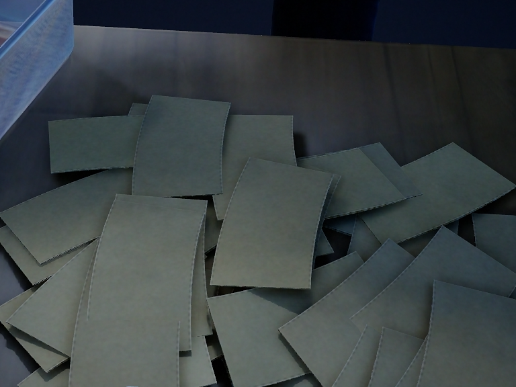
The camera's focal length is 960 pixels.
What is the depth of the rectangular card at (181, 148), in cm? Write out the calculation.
True span ≈ 6.1 cm
Endpoints: (137, 144), (222, 152)
Span in pixels = √((222 − 137)² + (152 − 144)²) = 85 px
Distance from the camera = focal length × true span / span in pixels = 960 × 6.1 / 85 = 68.9 cm
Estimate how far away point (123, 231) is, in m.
0.612
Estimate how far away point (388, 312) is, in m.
0.590
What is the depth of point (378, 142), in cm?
71.5
